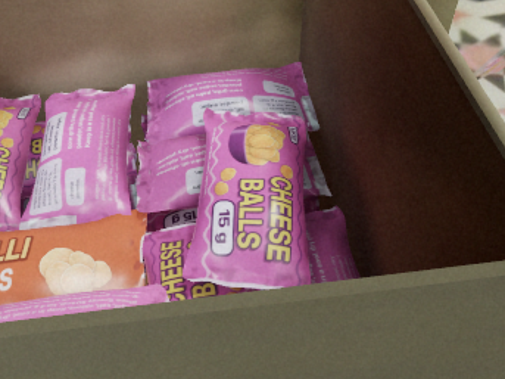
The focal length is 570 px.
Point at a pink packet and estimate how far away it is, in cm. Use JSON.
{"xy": [248, 254], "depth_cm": 32.4}
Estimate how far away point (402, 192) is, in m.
0.26
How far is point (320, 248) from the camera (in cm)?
34.5
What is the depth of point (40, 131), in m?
0.47
